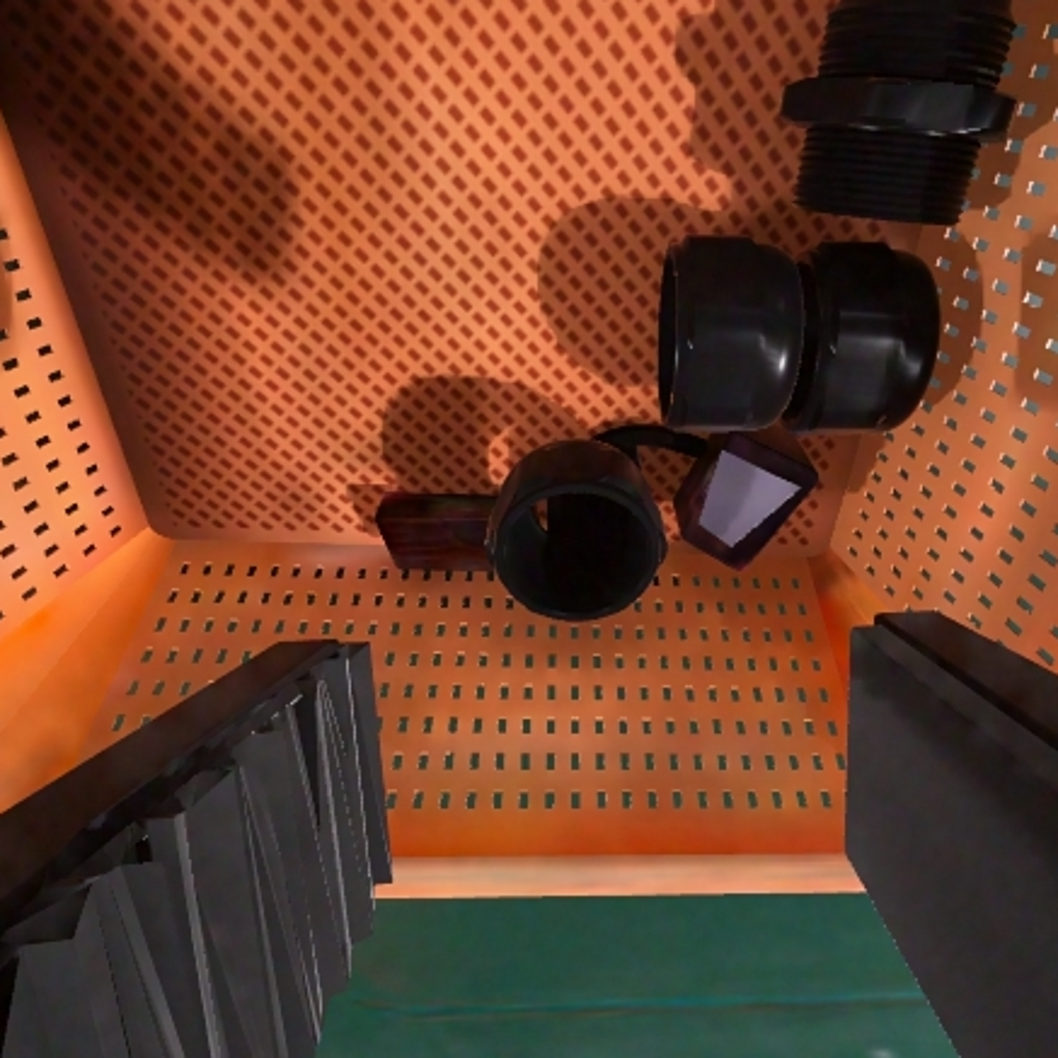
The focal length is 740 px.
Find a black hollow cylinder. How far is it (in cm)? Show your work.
Position in the image: (635, 538)
Edge pixels: (512, 595), (638, 468)
Size in the image = sqrt((638 - 512)**2 + (595 - 468)**2) = 179 px
Real size ~ 4.1 cm
Distance = focal length * real size / size in the image = 740 * 4.1 / 179 = 16.9 cm
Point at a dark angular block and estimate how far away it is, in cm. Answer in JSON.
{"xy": [713, 507], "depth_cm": 18.4}
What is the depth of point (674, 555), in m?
0.218
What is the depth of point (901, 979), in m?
0.400
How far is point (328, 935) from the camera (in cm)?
6.5
